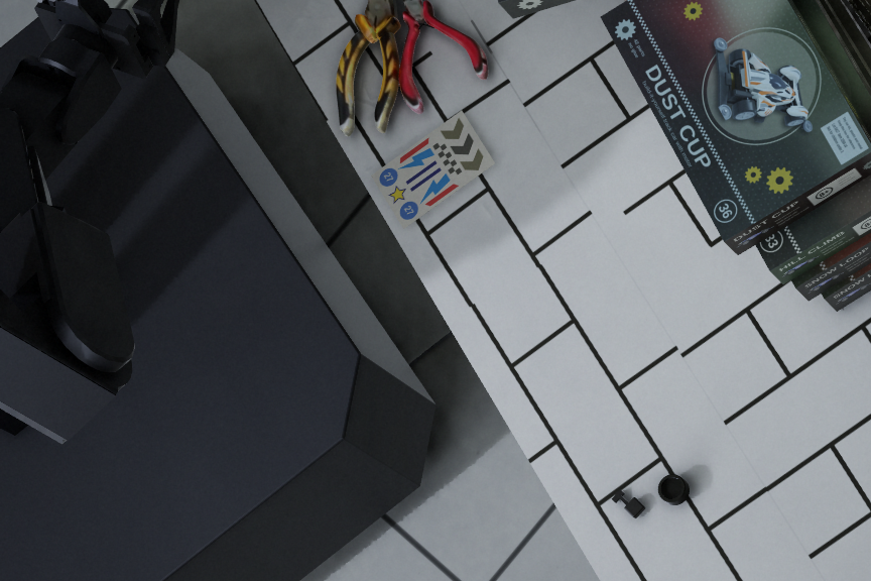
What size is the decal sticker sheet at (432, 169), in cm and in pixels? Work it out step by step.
Physical size ≈ 9.9 cm
Edge pixels: (387, 202), (478, 136)
Size in pixels = √((478 - 387)² + (202 - 136)²) = 112 px
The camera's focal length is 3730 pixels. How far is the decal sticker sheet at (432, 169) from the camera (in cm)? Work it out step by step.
Distance = focal length × physical size / size in pixels = 3730 × 9.9 / 112 = 329.7 cm
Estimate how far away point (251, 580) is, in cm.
381.2
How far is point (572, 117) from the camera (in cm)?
321.6
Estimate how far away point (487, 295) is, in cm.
319.6
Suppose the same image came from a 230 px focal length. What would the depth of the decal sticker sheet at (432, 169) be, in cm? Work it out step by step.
Distance = focal length × physical size / size in pixels = 230 × 9.9 / 112 = 20.3 cm
